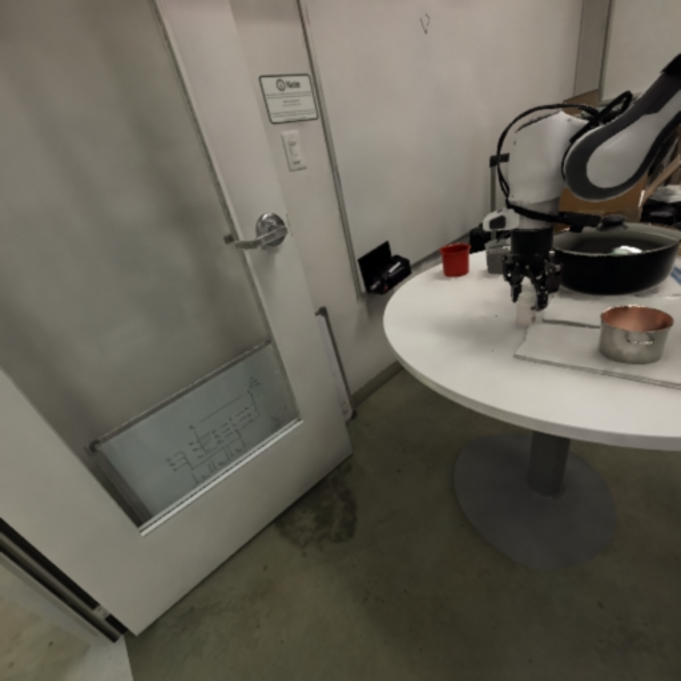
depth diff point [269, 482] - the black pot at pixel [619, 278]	0.477m
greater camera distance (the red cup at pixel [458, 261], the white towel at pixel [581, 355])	The red cup
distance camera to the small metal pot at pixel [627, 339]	0.536m
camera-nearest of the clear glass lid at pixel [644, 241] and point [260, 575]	The clear glass lid at pixel [644, 241]
